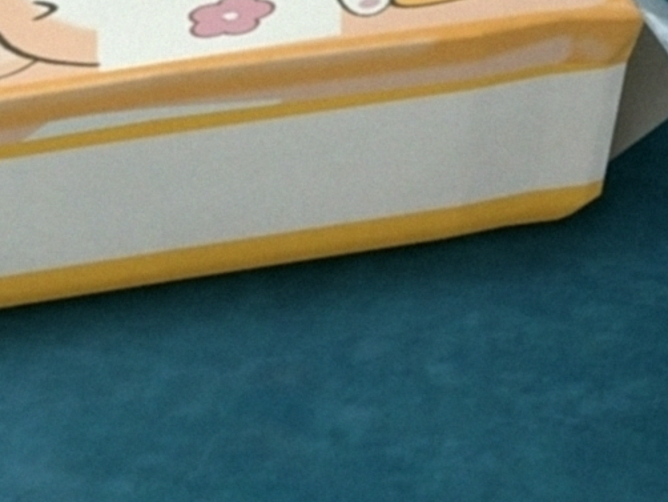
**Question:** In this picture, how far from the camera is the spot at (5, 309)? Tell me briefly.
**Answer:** Its depth is about 1.25 meters.

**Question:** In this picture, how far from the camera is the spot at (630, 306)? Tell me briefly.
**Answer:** Its depth is about 1.25 meters.

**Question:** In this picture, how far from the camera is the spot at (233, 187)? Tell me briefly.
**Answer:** Its depth is about 1.24 meters.

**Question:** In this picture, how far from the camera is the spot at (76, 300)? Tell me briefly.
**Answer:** Its depth is about 1.25 meters.

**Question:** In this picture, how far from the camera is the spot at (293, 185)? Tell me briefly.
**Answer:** Its depth is about 1.25 meters.

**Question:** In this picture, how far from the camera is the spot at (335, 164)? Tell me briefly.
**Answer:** Its depth is about 1.25 meters.

